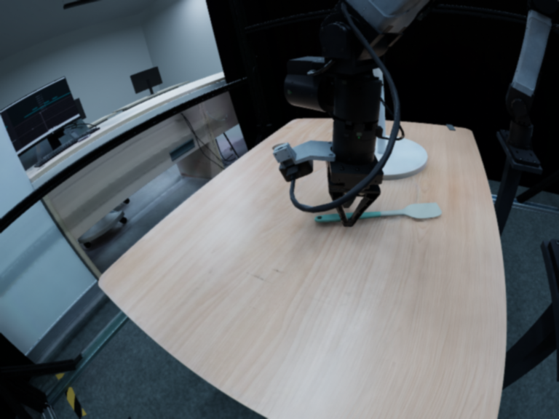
**Question:** Depth of the teal spatula at (417,209) from the viewer? (in centimetres)
**Answer:** Approx. 37.3 centimeters.

**Question:** Report the point-to-point distance between point (271,299) and point (206,334). (in centimetres)
**Answer:** Approx. 9.1 centimeters.

**Question:** Which is the far one, point (485,0) or point (479,378)?
**Answer:** Point (485,0).

**Question:** Let me know the depth of point (389,55). (in centimetres)
**Answer:** Approx. 130.6 centimeters.

**Question:** How far away from the viewer does point (271,299) sit? (in centimetres)
**Answer:** Approx. 30.4 centimeters.

**Question:** distance from camera to point (431,294)? (in centimetres)
**Answer:** Approx. 25.6 centimeters.

